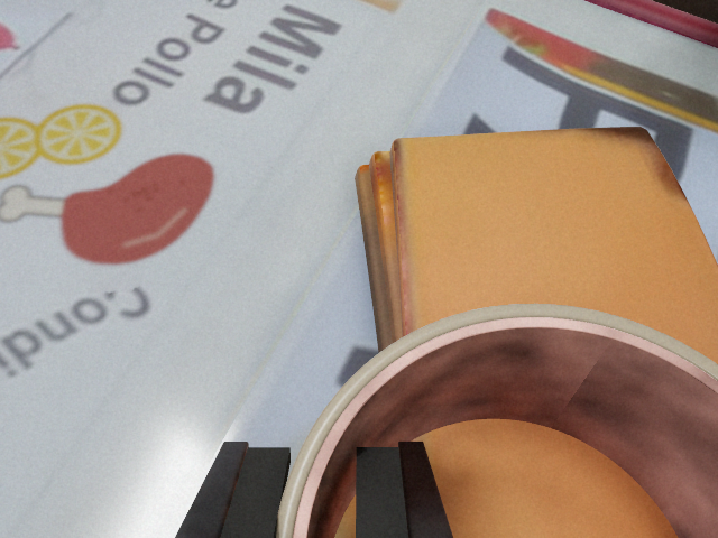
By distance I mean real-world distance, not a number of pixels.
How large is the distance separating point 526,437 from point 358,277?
0.076 m

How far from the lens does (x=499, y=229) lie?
0.219 meters

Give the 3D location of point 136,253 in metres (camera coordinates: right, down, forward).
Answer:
(-0.075, -0.005, 0.231)

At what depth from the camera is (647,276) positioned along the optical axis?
21.2cm

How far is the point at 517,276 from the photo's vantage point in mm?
211

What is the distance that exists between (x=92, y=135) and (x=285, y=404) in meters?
0.132

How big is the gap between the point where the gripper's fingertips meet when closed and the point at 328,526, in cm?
0.9

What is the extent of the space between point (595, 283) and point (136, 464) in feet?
0.481

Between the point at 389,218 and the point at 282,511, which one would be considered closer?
the point at 282,511

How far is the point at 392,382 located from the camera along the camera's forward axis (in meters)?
0.115

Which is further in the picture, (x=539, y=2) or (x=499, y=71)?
(x=539, y=2)

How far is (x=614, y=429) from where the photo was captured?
142 millimetres

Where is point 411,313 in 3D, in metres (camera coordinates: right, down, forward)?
(0.016, 0.013, 0.205)

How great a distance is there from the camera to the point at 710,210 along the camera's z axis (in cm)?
26.9

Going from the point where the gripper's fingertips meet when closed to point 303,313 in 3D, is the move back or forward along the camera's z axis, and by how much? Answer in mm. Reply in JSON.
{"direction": "forward", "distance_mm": 98}

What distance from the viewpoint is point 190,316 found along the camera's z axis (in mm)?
221

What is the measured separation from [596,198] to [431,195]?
0.177 feet

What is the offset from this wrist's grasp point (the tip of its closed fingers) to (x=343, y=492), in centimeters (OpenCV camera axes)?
(0.3, 0.2, 1.2)

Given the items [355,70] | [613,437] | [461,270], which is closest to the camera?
[613,437]

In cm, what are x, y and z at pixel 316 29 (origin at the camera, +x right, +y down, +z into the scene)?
(-1.9, -10.6, 30.3)

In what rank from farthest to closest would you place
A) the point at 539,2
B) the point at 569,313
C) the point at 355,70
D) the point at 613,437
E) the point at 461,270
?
the point at 539,2 → the point at 355,70 → the point at 461,270 → the point at 613,437 → the point at 569,313

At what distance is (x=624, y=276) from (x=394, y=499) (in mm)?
135

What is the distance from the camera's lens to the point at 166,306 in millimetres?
222

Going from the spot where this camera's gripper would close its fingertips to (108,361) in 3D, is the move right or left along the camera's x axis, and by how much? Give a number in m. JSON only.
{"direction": "left", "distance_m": 0.071}

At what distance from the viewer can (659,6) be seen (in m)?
0.335

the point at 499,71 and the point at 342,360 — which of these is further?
the point at 499,71
